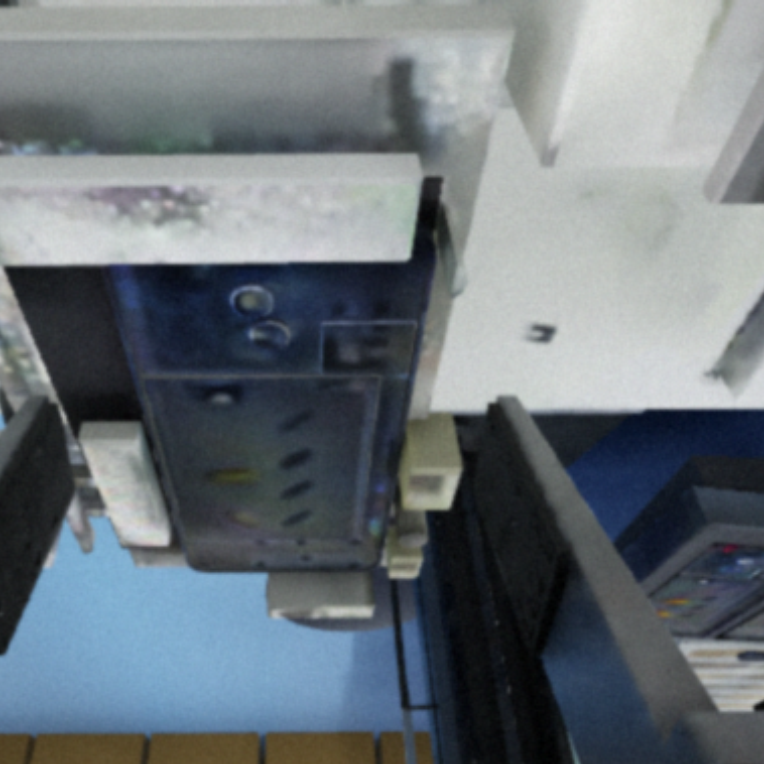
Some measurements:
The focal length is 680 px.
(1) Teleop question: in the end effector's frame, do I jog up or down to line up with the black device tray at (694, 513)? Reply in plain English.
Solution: In gripper coordinates, the vertical direction toward the black device tray at (694, 513) is down.
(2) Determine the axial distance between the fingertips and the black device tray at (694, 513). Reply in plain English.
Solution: Along where the gripper points, the separation between its tips and the black device tray at (694, 513) is 22.3 cm.
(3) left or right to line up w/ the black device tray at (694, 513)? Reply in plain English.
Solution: Horizontally, the black device tray at (694, 513) is offset from the gripper to the right.
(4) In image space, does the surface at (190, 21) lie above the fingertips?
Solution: Yes.
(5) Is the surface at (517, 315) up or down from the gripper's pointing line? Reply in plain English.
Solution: In the gripper frame, pointing straight at the surface at (517, 315) requires the gripper to move down.
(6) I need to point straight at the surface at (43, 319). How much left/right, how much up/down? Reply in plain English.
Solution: Centering the claw on the surface at (43, 319) means moving it 5.9 cm to the left and 1.2 cm up.
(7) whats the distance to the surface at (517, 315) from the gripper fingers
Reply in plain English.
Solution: The surface at (517, 315) is located 18.6 cm from the end effector's fingertips.
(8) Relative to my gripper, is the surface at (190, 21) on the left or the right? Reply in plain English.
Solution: Horizontally, the surface at (190, 21) is offset from the gripper to the left.
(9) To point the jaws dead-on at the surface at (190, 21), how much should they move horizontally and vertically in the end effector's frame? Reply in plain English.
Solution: The alignment correction needed for the surface at (190, 21) in the gripper's own frame is 1.5 cm to the left and 7.9 cm up.
